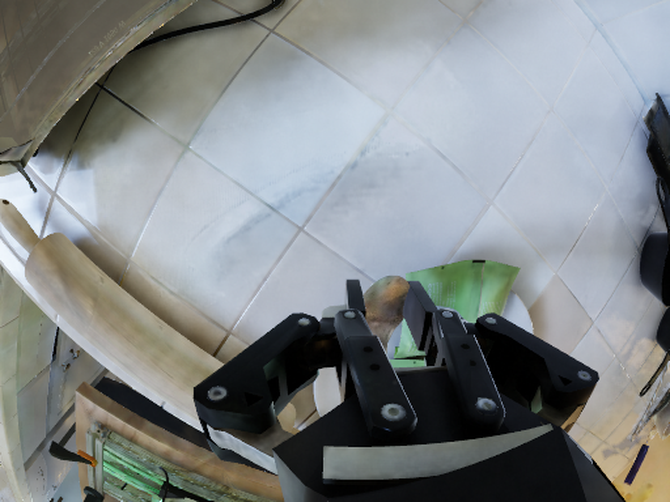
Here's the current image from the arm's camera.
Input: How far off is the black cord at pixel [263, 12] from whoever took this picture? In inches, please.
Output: Roughly 7.4in.
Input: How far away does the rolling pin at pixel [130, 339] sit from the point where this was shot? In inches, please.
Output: 7.8in, roughly.
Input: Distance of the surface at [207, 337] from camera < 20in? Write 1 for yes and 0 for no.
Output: 1
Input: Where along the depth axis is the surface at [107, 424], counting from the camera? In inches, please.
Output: About 15.9in.
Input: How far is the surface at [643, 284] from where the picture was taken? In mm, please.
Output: Approximately 268mm.
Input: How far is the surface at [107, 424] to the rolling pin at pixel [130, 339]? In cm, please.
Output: It's about 40.8cm.
